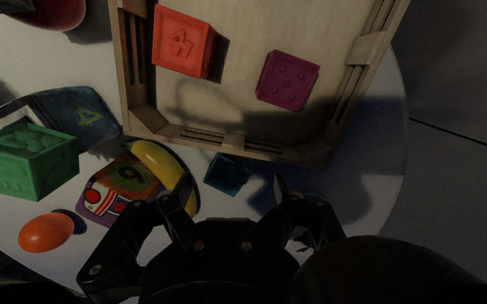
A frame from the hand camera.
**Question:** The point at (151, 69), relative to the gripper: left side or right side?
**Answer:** left

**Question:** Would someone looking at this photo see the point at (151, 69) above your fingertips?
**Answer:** yes

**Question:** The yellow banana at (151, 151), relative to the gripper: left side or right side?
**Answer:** left

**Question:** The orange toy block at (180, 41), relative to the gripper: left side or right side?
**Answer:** left

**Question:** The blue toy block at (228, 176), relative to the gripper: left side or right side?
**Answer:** left

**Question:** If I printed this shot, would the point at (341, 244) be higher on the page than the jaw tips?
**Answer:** no

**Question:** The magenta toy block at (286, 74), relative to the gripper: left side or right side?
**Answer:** right

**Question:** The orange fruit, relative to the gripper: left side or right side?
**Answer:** left

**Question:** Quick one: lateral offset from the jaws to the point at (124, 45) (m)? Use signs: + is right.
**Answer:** -0.116

